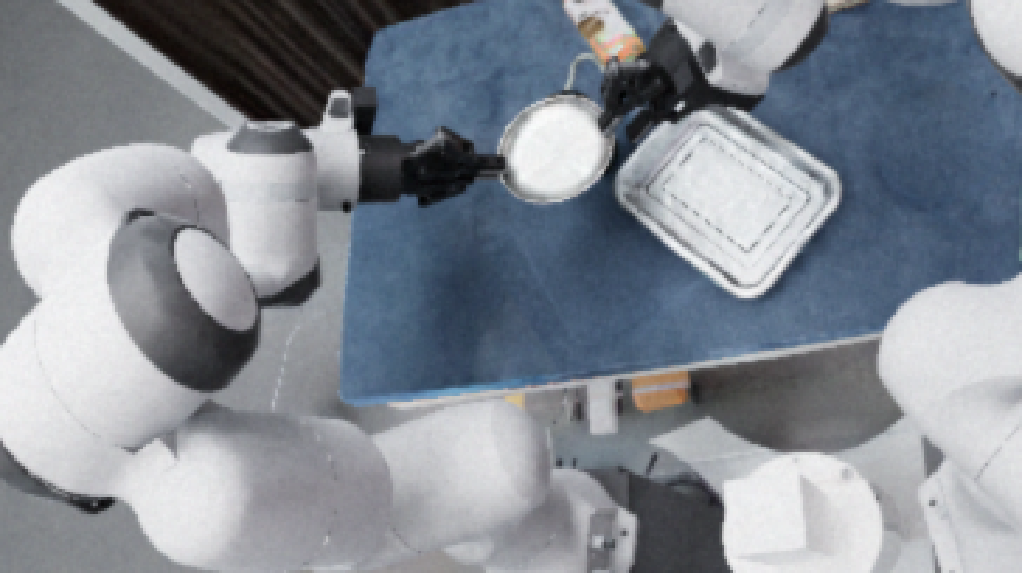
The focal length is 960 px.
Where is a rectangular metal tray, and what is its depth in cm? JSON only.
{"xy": [694, 203], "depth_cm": 116.8}
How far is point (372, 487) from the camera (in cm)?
62.9
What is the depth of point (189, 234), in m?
0.50
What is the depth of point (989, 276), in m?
1.00
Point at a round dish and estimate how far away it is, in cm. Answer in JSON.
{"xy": [565, 133], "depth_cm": 108.3}
